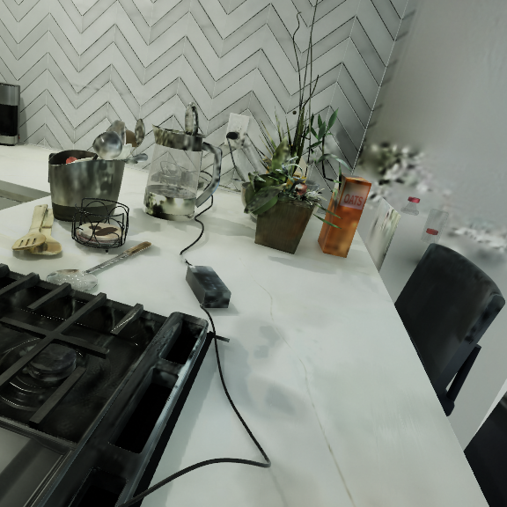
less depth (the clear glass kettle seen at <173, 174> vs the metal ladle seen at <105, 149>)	The metal ladle.
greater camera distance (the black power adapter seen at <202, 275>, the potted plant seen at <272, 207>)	The potted plant.
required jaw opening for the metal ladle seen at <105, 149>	0.064 metres.
